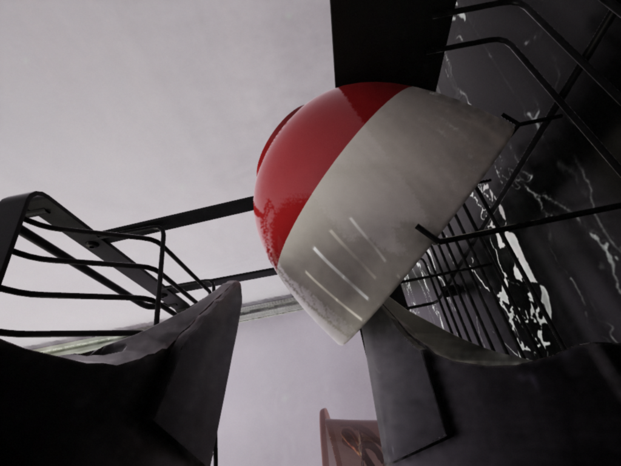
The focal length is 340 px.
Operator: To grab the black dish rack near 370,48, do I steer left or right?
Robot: Right.
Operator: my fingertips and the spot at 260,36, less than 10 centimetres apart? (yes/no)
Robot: No.
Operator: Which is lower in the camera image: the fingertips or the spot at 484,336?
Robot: The spot at 484,336.
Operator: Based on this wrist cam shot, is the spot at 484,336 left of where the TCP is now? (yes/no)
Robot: No.
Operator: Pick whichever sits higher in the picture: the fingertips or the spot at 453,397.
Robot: The fingertips.
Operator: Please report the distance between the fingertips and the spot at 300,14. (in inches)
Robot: 8.2 inches.
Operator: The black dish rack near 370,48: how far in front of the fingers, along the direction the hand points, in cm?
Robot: 7.0 centimetres.
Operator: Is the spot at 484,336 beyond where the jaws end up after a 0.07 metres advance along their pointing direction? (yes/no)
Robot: No.
